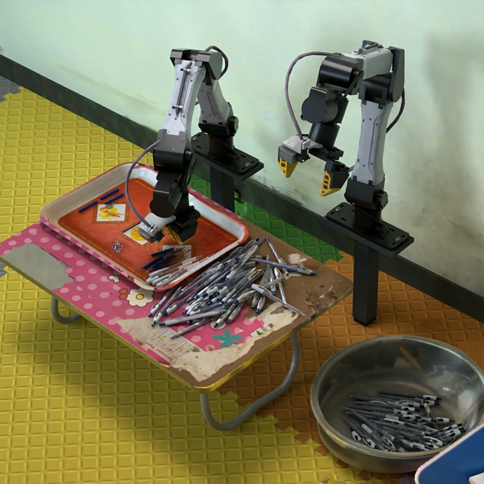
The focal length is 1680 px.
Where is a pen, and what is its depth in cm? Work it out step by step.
Position in the image: (305, 270)
Opposite edges: (254, 258), (316, 273)
Size in the image = √((316 − 254)² + (273 − 258)²) = 64 px
Physical size ≈ 14.3 cm
Distance from the camera = focal length × physical size ÷ size in the image = 1680 × 14.3 ÷ 64 = 375.4 cm
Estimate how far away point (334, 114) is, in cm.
342.6
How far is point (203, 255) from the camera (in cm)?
384.2
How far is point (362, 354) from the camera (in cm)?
385.9
